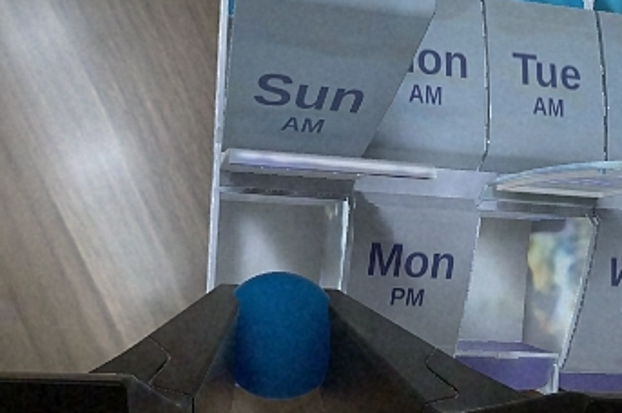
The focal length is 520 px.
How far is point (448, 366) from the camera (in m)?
0.069
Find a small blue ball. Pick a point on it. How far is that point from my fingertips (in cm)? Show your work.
Where the fingertips would meet: pixel (275, 310), depth ≈ 11.0 cm
Small blue ball: pixel (280, 345), depth ≈ 8.9 cm
Ahead = object depth - fingertip depth = 8.9 - 11.0 = -2.1 cm
Right of the fingertips ≈ 0.1 cm
Down from the fingertips ≈ 0.4 cm
Straight-line distance = √(ahead² + right² + down²) = √((-2.1)² + 0.1² + 0.4²) = 2.1 cm
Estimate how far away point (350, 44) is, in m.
0.085
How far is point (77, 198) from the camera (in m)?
0.139
